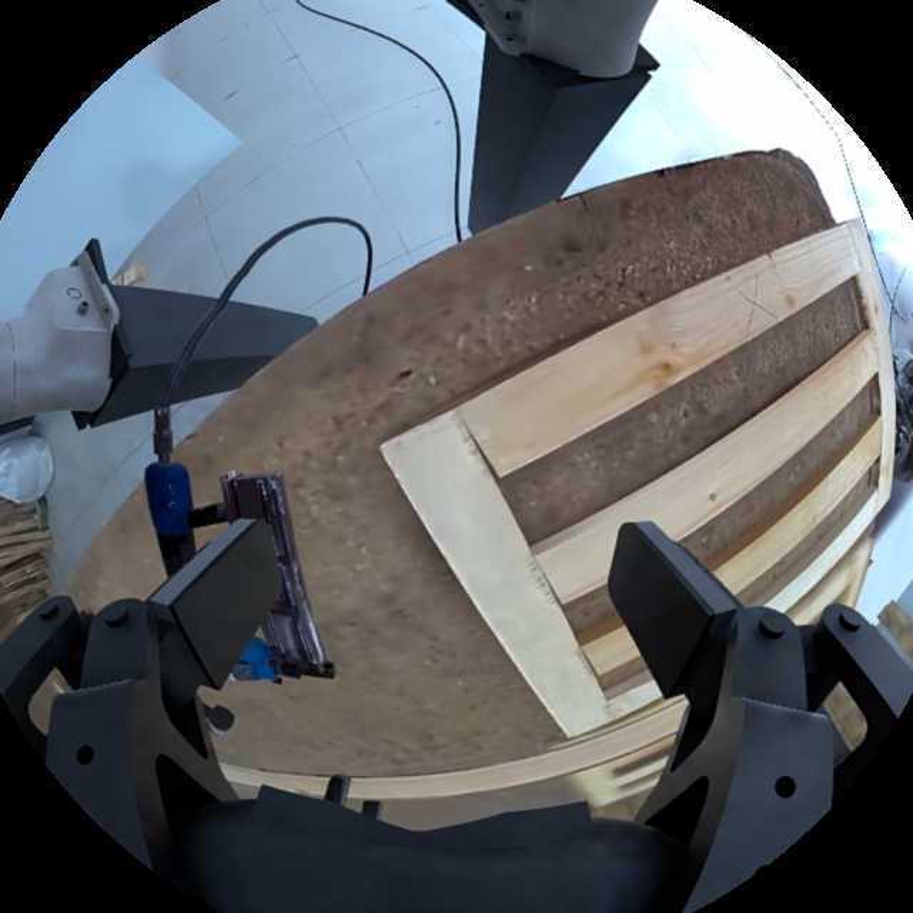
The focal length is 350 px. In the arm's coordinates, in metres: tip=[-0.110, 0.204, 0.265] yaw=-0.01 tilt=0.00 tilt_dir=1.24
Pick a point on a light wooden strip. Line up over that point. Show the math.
Light wooden strip: pixel (588, 748)
Where the gripper would land: (451, 413)
Offset right in the picture ~ 0.118 m
Offset up in the picture ~ -0.255 m
Picture right, in the arm's axes = (cos(yaw), sin(yaw)) = (cos(-0.01), sin(-0.01)) = (1.000, -0.010)
Picture up, in the arm's axes = (-sin(yaw), cos(yaw)) = (0.010, 1.000)
Move = offset right * picture right + offset up * picture up = 0.118 * (1.000, -0.010) + (-0.255) * (0.010, 1.000) = (0.115, -0.256) m
Target = tip + move = (-0.110, 0.204) + (0.115, -0.256) = (0.005, -0.052) m
Distance to move = sqrt(0.115**2 + (-0.256)**2) = 0.281 m
Lined up before moving (within 0.02 m)? 0.281 >= 0.02, so no
